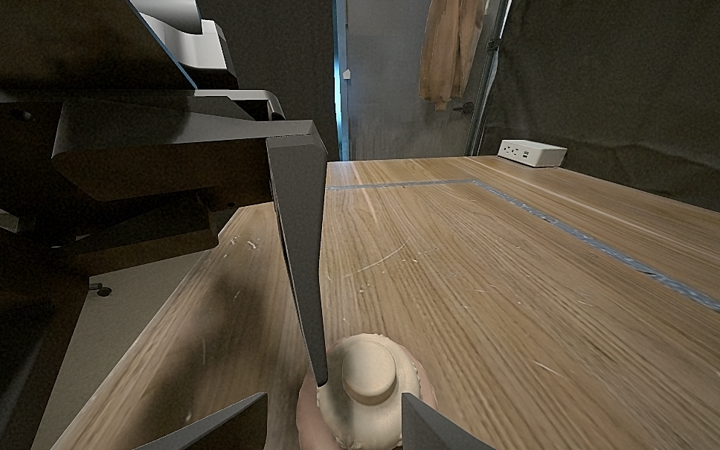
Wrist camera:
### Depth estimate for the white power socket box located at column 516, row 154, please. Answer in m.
0.612 metres

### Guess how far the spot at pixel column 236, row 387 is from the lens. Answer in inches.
5.3 inches

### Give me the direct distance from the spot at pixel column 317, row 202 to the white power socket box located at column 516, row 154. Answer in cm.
71.7 centimetres

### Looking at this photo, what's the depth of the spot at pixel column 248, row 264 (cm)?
23.9 centimetres

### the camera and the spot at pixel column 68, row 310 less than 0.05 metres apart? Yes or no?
no

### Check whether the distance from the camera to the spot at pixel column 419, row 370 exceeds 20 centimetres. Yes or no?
no

